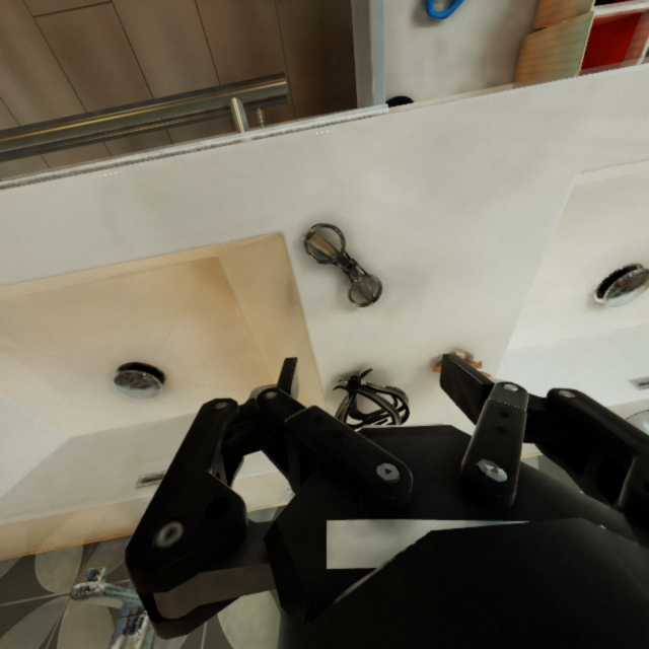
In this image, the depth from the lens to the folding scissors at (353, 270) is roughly 19.0cm.
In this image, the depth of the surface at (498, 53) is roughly 32.8cm.
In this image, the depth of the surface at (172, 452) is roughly 42.2cm.
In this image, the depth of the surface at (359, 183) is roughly 16.0cm.
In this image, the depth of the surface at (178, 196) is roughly 15.3cm.
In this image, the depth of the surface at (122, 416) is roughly 45.7cm.
